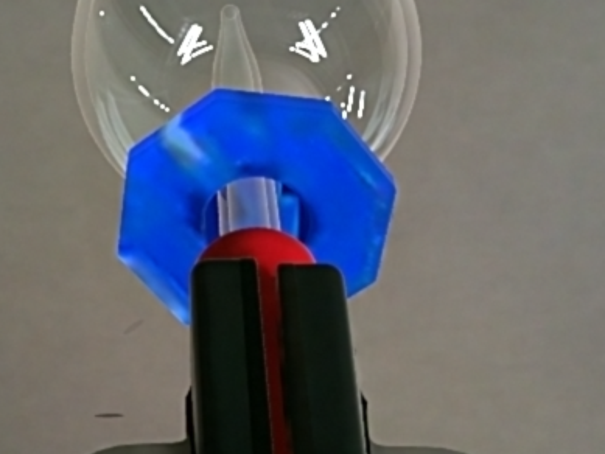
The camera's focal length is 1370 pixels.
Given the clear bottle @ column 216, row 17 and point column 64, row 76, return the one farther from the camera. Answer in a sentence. Between the clear bottle @ column 216, row 17 and point column 64, row 76, the greater distance from the camera belongs to point column 64, row 76.
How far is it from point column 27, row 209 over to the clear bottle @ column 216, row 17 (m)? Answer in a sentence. The real-world distance between point column 27, row 209 and the clear bottle @ column 216, row 17 is approximately 0.114 m.
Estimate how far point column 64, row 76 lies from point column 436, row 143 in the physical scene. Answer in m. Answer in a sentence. Taking depth into account, point column 436, row 143 and point column 64, row 76 are 0.081 m apart.
